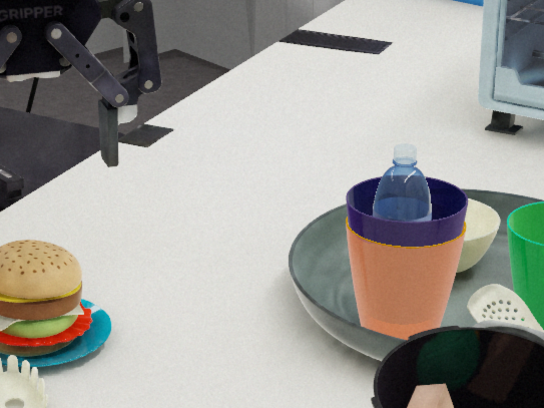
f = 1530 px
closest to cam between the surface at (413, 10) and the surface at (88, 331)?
surface at (88, 331)
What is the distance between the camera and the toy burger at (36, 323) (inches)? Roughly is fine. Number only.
38
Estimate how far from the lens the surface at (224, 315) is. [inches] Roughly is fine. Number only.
41
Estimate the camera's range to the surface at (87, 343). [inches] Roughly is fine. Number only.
40
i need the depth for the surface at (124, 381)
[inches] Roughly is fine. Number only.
38
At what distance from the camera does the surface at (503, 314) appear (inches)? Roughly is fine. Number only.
38
